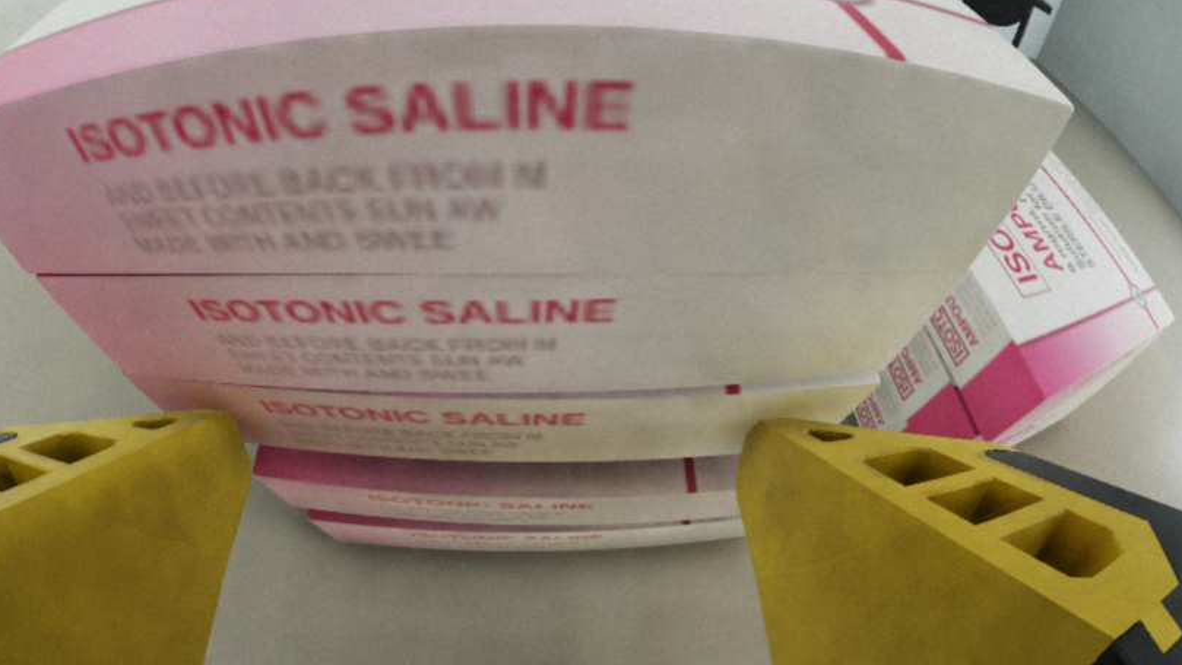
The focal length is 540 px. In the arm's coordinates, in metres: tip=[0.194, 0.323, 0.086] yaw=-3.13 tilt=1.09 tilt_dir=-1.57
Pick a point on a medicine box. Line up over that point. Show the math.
Medicine box: pixel (569, 534)
Going straight down, the gripper lands at: (496, 527)
Offset right in the picture: about 0.017 m
Offset up in the picture: about -0.001 m
Picture right, in the arm's axes = (cos(yaw), sin(yaw)) = (cos(-3.13), sin(-3.13)) = (-1.000, -0.012)
Picture up, in the arm's axes = (-sin(yaw), cos(yaw)) = (0.012, -1.000)
Move = offset right * picture right + offset up * picture up = 0.017 * (-1.000, -0.012) + (-0.001) * (0.012, -1.000) = (-0.017, 0.001) m
New position = tip + move = (0.194, 0.323) + (-0.017, 0.001) = (0.177, 0.324) m
Distance to move = sqrt((-0.017)^2 + 0.001^2) = 0.017 m
Lined up before the move (within 0.02 m)? 0.017 < 0.02, so yes
